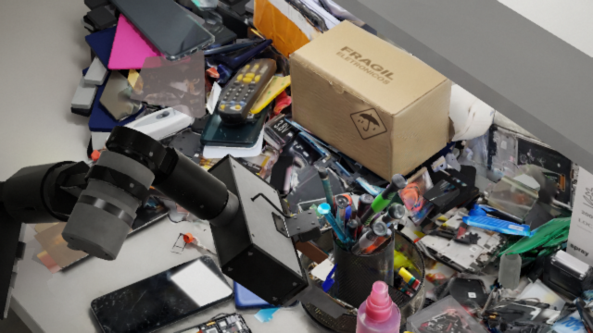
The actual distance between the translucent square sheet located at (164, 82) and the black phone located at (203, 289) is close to 32 cm.
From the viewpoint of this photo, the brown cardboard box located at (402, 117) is 155 cm away.
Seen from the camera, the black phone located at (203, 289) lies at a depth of 157 cm.
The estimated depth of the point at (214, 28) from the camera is 188 cm.
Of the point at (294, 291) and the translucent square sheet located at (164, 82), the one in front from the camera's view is the point at (294, 291).
